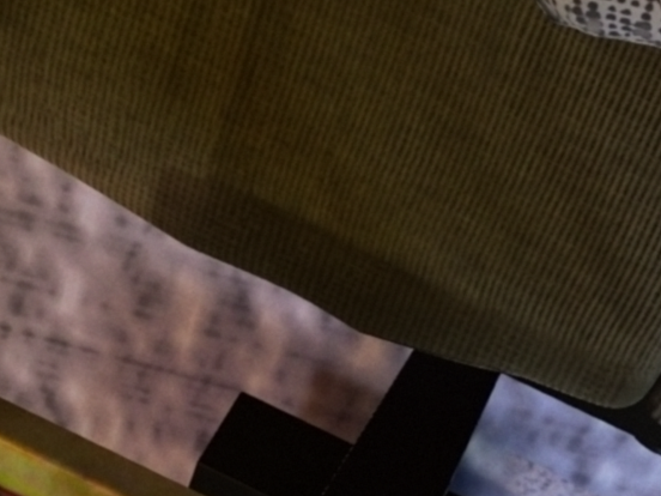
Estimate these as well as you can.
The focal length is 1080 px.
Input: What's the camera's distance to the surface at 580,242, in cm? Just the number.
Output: 69.2
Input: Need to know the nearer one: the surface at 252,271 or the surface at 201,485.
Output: surface at 252,271
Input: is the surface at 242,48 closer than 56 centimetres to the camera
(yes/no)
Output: No.
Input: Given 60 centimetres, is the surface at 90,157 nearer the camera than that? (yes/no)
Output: No.
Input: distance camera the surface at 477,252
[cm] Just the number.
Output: 71.8
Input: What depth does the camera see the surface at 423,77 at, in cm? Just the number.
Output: 69.8
